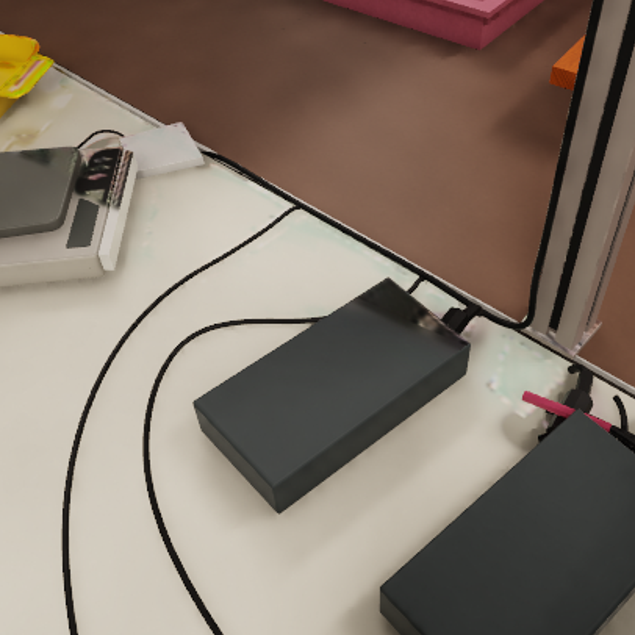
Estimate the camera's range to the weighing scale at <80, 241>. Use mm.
Close to 647 millimeters.
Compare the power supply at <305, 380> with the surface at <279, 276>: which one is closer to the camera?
That's the power supply at <305, 380>.
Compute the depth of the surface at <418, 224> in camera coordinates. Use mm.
The surface at <418, 224> sits about 682 millimeters away.
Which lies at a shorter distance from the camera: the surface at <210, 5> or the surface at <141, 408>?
The surface at <141, 408>, I think.
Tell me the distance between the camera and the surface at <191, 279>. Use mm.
Roughly 654 millimeters.
